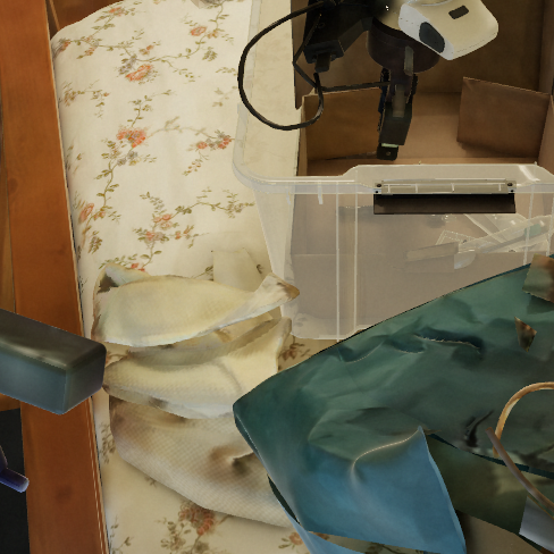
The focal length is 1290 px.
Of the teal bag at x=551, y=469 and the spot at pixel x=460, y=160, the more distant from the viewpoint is the spot at pixel x=460, y=160.
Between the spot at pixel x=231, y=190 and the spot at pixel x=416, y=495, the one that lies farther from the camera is the spot at pixel x=231, y=190.
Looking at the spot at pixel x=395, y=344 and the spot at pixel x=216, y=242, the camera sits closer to the spot at pixel x=395, y=344.
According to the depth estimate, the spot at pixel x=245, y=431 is 106.0 centimeters from the camera.
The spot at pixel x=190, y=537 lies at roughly 121.1 centimeters from the camera.
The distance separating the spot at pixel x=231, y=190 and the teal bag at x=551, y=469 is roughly 66.7 centimeters.
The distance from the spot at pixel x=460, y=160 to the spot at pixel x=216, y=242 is 30.9 centimeters.
